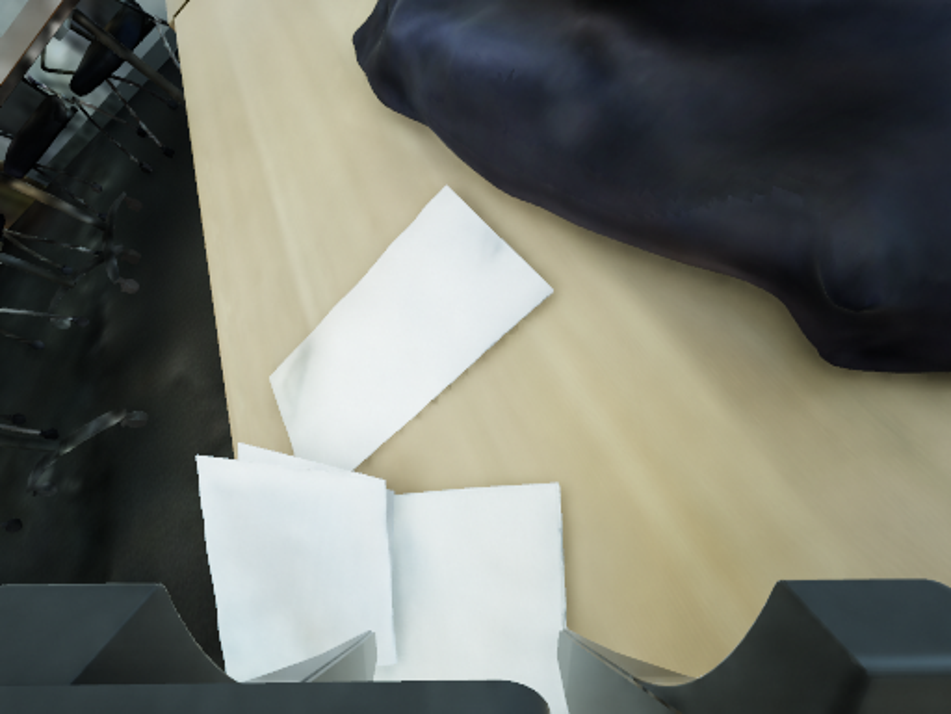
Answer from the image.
Which direction, left or right, aligns the end effector with the white folded paper located at column 431, row 307? Answer in JSON.
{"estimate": "left"}

Pixel column 836, row 15, left of the hand or right of it? Answer in JSON.
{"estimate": "right"}

How far should you strafe to line up with pixel column 435, row 203? Use metres. Round it. Answer in JSON. Count right as positive.
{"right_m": -0.02}

